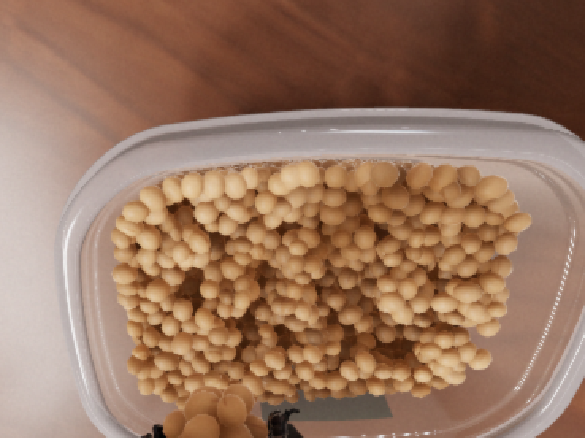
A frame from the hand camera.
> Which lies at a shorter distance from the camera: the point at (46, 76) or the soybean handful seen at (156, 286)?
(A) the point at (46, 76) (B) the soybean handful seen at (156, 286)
(B)
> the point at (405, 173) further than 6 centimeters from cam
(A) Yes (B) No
(A)
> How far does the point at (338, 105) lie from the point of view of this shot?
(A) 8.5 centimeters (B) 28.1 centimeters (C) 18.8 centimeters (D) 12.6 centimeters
(C)
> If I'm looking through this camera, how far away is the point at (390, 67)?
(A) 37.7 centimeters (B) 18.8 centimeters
(B)
